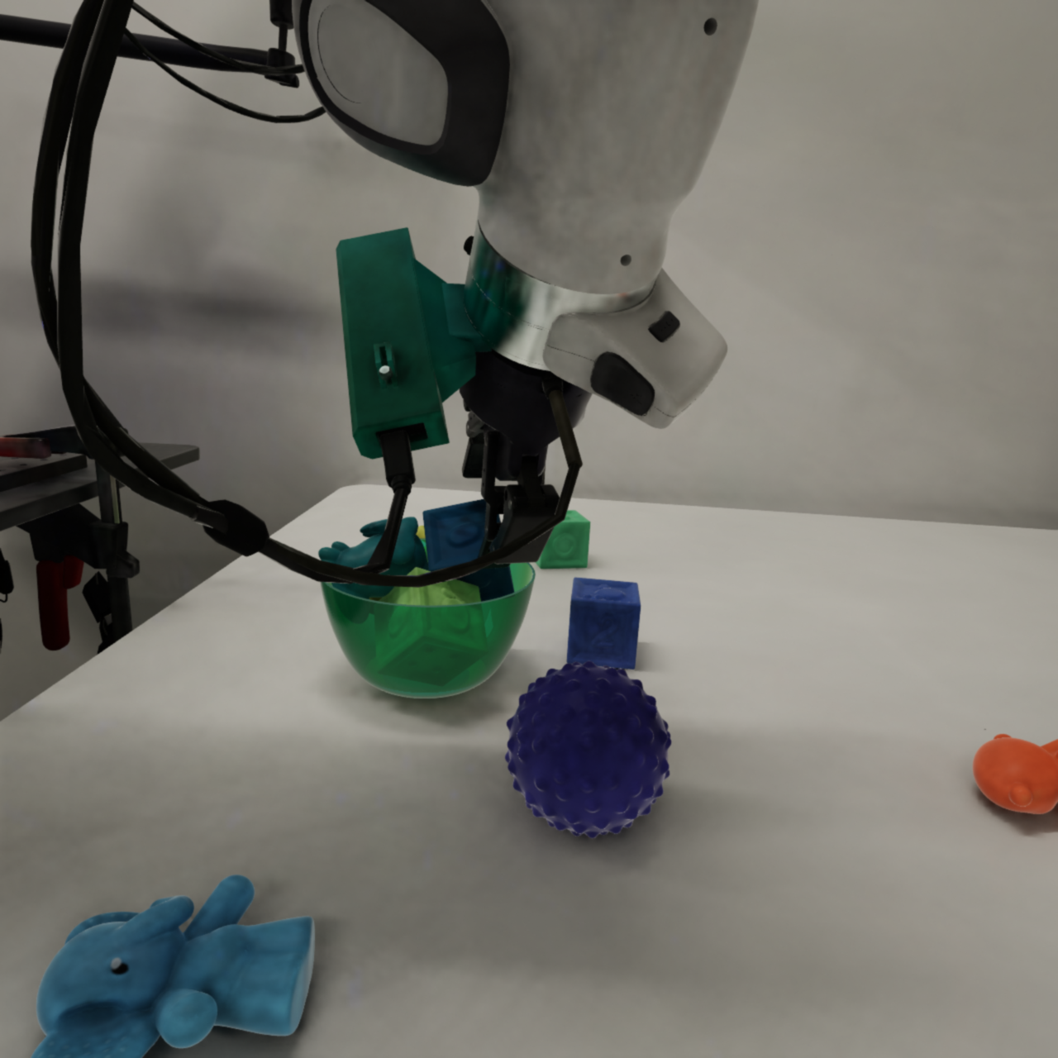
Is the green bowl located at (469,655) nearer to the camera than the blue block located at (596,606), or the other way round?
the green bowl
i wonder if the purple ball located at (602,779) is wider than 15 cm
no
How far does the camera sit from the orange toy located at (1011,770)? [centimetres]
41.0 cm
